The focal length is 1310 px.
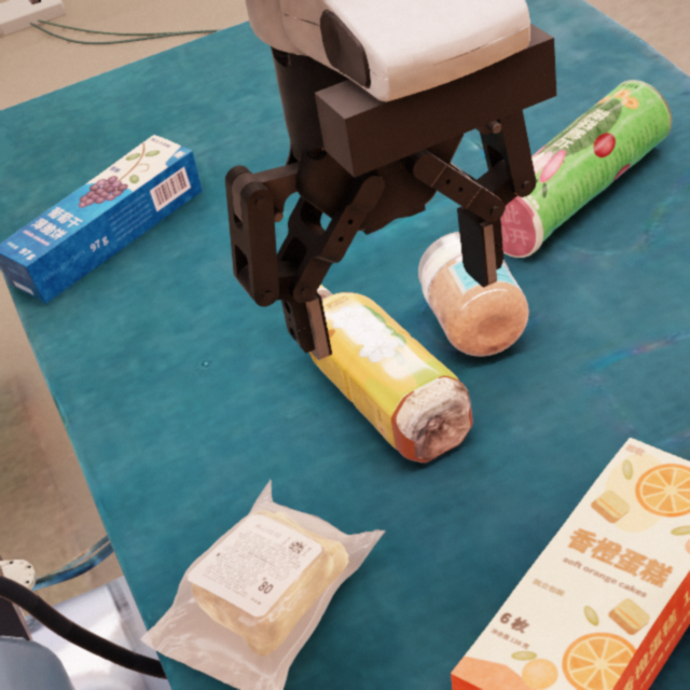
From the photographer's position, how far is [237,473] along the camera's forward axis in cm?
99.3

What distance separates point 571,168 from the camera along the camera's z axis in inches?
44.32

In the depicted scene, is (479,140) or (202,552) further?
(479,140)

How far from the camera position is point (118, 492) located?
99.6cm

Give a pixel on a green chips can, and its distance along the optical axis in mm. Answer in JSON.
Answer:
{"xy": [610, 154], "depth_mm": 1149}

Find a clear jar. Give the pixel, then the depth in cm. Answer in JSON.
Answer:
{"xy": [458, 304], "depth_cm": 101.0}

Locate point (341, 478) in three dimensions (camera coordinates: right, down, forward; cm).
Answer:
(-0.3, 9.9, 97.4)

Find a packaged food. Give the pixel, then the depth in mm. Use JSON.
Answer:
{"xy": [216, 631], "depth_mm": 843}

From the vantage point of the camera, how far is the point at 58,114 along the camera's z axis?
4.724 feet

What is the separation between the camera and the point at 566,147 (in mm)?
1137

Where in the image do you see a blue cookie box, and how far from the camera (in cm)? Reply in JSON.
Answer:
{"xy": [110, 212], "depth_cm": 120.7}

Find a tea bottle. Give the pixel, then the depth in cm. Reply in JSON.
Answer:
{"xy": [435, 426], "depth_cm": 95.8}

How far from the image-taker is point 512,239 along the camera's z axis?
1.125 meters

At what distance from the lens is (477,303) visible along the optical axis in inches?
39.53

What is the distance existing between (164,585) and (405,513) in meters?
0.178

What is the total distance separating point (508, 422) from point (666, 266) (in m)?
0.221

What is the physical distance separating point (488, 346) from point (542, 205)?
149 millimetres

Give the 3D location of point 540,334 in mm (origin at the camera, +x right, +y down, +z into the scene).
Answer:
(158, -8, 1061)

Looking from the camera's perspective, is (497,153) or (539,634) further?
(539,634)

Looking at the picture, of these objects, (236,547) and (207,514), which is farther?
(207,514)

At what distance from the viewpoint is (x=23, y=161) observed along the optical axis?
1378 millimetres

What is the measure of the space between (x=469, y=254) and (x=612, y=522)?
27.7 cm
